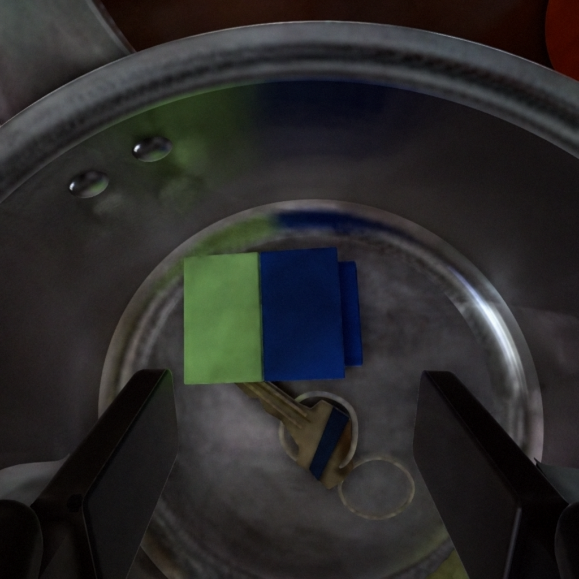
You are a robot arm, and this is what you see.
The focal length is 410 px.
[request] How wide do my fingers need to spread to hold the blue block seen at x=314, y=338? Reply in plain English.
[reply] Edge to edge, the blue block seen at x=314, y=338 spans 0.024 m.
[request] closer to camera: the blue block seen at x=314, y=338 or the key? Reply in plain English.
[reply] When the blue block seen at x=314, y=338 and the key are compared by distance to the camera, the closer is the blue block.
[request] How far apart, point to point, are the key seen at x=320, y=444 and the blue block seen at x=314, y=338? Reply in plain English.
[reply] The 3D distance between the key seen at x=320, y=444 and the blue block seen at x=314, y=338 comes to 0.048 m.
